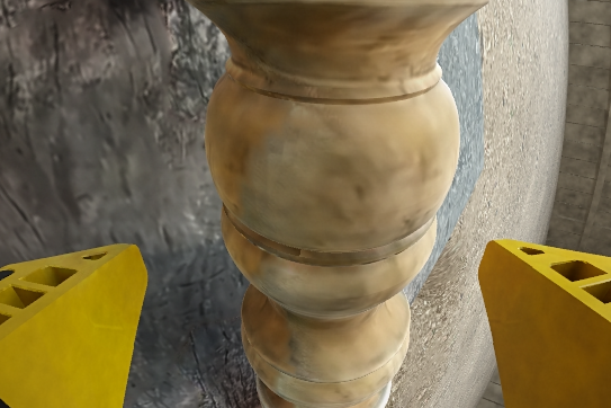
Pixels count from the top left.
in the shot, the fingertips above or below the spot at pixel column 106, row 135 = below
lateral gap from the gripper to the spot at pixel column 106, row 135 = left: 9 cm
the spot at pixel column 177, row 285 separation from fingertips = 13 cm
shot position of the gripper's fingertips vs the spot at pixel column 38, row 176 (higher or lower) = lower
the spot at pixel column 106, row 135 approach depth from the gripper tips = 7 cm
